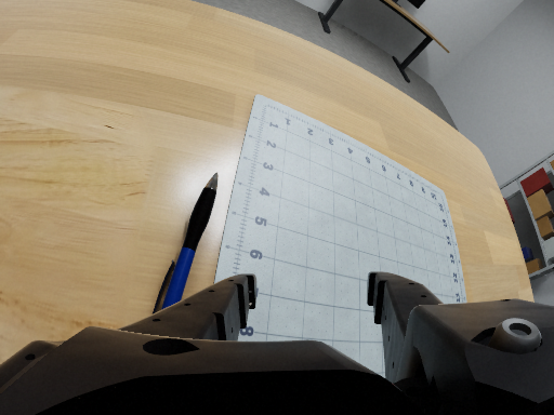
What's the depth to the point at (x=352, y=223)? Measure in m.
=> Roughly 0.233 m.
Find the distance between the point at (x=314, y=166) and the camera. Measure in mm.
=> That's 243 mm.
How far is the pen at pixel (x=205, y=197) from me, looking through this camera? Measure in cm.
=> The depth is 17.0 cm.
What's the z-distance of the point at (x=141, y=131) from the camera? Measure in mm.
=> Around 183 mm.
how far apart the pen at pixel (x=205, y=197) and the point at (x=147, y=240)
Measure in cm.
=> Roughly 4.6 cm in a straight line.
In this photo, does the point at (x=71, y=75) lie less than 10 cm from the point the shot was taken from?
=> no
